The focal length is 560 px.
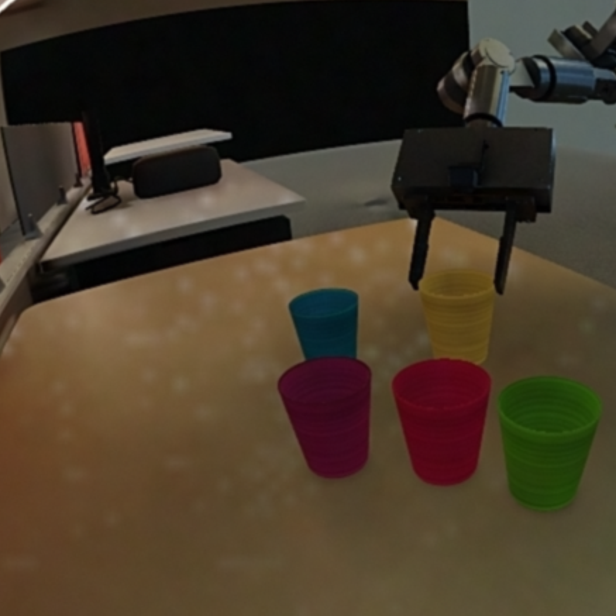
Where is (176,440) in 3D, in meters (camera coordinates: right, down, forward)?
(-0.134, 0.128, 0.540)

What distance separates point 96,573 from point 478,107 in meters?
0.581

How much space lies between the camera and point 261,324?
777mm

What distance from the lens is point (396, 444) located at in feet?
1.571

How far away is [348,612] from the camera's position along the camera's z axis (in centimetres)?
32.0

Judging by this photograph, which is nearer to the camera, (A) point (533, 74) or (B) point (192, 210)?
(A) point (533, 74)

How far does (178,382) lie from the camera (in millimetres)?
654

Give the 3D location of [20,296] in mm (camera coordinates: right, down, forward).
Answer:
(-648, -35, 1149)

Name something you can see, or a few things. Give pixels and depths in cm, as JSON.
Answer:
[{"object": "blue plastic cup", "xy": [315, 323], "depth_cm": 57.0}, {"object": "pink plastic cup", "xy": [443, 444], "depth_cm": 39.2}, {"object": "purple plastic cup", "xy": [324, 396], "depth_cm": 48.5}, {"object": "yellow plastic cup", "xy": [460, 323], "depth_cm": 50.0}, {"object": "green plastic cup", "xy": [547, 416], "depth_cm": 39.8}]

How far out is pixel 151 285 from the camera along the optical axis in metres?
1.034

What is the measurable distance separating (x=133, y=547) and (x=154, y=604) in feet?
0.217

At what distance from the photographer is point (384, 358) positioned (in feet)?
2.075

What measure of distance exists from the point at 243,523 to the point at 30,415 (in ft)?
1.216

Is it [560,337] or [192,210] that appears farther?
[192,210]

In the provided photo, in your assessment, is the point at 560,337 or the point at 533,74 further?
the point at 533,74

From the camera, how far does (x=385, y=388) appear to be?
572mm

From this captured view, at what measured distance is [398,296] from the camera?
802mm

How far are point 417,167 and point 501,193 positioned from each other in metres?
0.096
